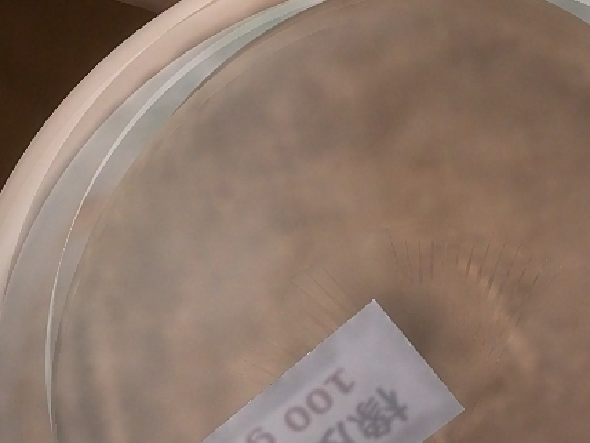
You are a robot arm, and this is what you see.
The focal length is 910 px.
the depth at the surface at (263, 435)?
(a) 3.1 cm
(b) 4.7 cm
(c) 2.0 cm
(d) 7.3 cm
d
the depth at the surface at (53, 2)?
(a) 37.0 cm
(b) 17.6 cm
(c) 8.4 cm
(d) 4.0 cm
b
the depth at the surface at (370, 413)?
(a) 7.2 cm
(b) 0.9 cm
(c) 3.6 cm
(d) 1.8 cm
a
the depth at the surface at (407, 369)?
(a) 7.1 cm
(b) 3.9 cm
a
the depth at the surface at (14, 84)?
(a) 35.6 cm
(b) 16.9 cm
b
